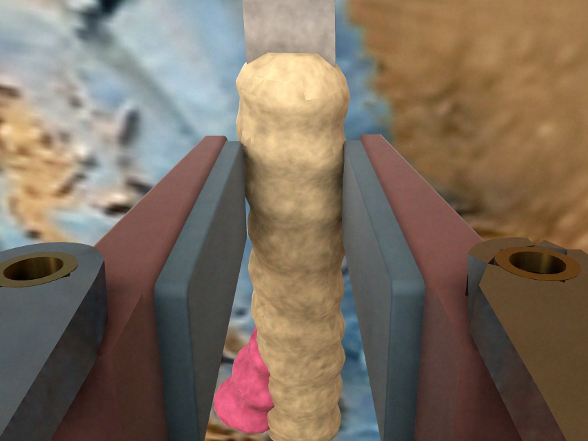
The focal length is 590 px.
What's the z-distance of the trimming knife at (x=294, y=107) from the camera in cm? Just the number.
9.7

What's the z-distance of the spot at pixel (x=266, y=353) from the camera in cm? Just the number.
13.2

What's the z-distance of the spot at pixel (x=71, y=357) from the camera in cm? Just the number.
3.5

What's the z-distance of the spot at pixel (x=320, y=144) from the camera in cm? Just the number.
10.2

